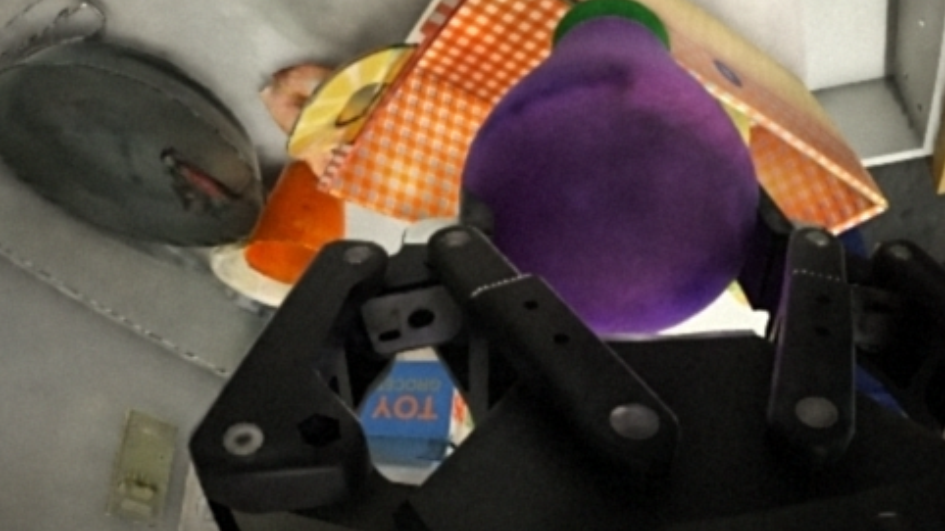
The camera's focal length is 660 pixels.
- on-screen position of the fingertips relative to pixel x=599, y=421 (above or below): above
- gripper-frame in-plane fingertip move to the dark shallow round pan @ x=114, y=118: left 33 centimeters; down 8 centimeters
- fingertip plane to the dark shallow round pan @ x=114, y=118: 28 centimeters
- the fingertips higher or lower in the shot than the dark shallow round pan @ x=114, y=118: lower
